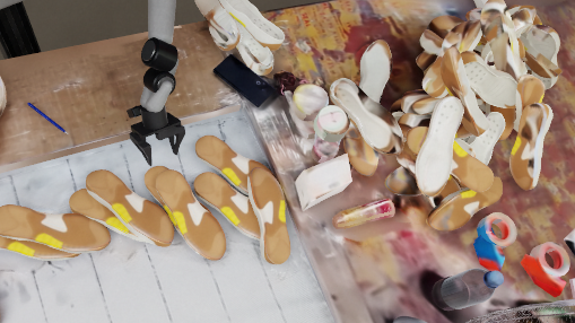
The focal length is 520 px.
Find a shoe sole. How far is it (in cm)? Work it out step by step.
Pixel: (192, 215)
Opposite edges: (162, 171), (220, 259)
Size in the image = √((220 - 162)² + (259 - 171)²) = 105 px
Physical size ≈ 26.9 cm
Distance = focal length × physical size / size in the image = 520 × 26.9 / 105 = 133.2 cm
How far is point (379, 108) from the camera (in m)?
1.448
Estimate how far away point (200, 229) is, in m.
1.322
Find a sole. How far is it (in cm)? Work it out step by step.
Pixel: (69, 234)
Opposite edges: (48, 246), (52, 213)
Size in the image = √((52 - 48)² + (246 - 213)²) = 33 px
Physical size ≈ 8.0 cm
Distance = focal length × physical size / size in the image = 520 × 8.0 / 33 = 126.1 cm
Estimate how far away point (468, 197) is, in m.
1.450
